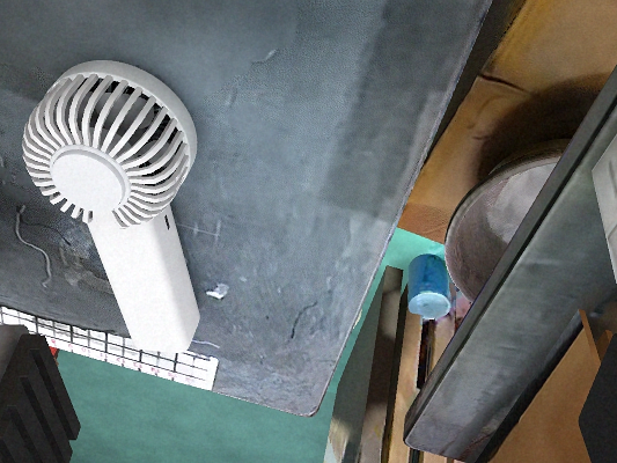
What depth does the camera see pixel (602, 342) at? Tell me briefly.
The depth of pixel (602, 342) is 12.2 inches.
Guess how far the white handheld fan at (96, 182) is from the lens. Tell me briefly.
The range from the camera to the white handheld fan at (96, 182) is 9.8 inches.
Please identify which of pixel (14, 234) and pixel (468, 247) is nearest the camera. Tell me briefly.
Measured from the camera, the closer of pixel (14, 234) and pixel (468, 247) is pixel (14, 234).
Determine whether pixel (518, 453) is located at a distance greater than 9 inches from the camera. Answer yes or no.
Yes
How far back from the lens is pixel (137, 97)? Tell me briefly.
Seen from the camera, pixel (137, 97) lies at a depth of 9.7 inches.
Depth of pixel (152, 24) from the viewer? Tell me briefly.
The z-distance from the camera to pixel (152, 24) is 9.7 inches.
What's the camera's distance to pixel (308, 123)? Tell me briefly.
From the lens, pixel (308, 123) is about 10.3 inches away.
how far the white handheld fan at (96, 182) from pixel (152, 24)
Tell me briefly.
The 3D distance between the white handheld fan at (96, 182) and pixel (152, 24) comes to 2.4 inches.
